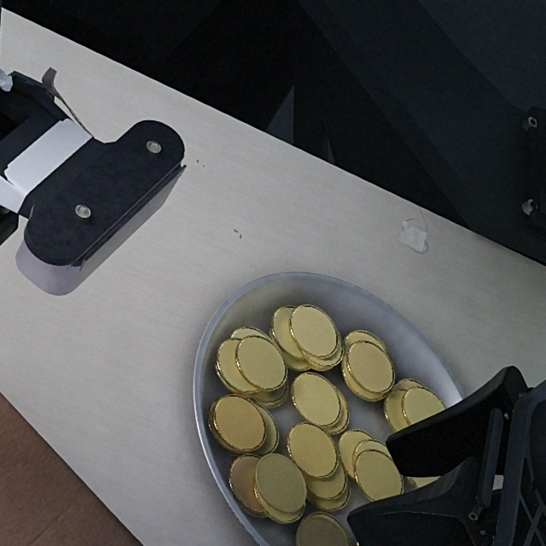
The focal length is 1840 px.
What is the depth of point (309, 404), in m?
1.03
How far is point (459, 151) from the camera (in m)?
1.18
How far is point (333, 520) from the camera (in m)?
1.00
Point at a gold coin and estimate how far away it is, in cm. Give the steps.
Location: (320, 462)
Edges: (292, 426), (332, 473)
Apparent size = sqrt((332 - 292)^2 + (473 - 426)^2) = 62 px
Actual size: about 3.4 cm
Depth = focal length * actual size / apparent size = 1840 * 3.4 / 62 = 100.9 cm
